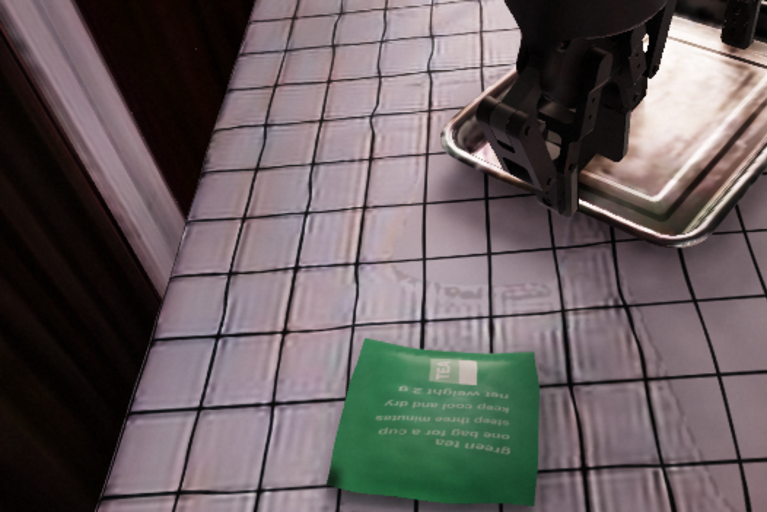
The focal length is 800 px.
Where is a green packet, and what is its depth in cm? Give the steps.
Position in the image: (432, 428)
Opposite edges: (341, 415), (537, 431)
Apparent size = √((537 − 341)² + (431 − 415)²) = 197 px
Real size ≈ 9.9 cm
Distance = focal length × real size ÷ apparent size = 800 × 9.9 ÷ 197 = 40.2 cm
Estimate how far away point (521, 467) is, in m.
0.375
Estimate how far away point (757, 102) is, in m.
0.533
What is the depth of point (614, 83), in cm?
42.1
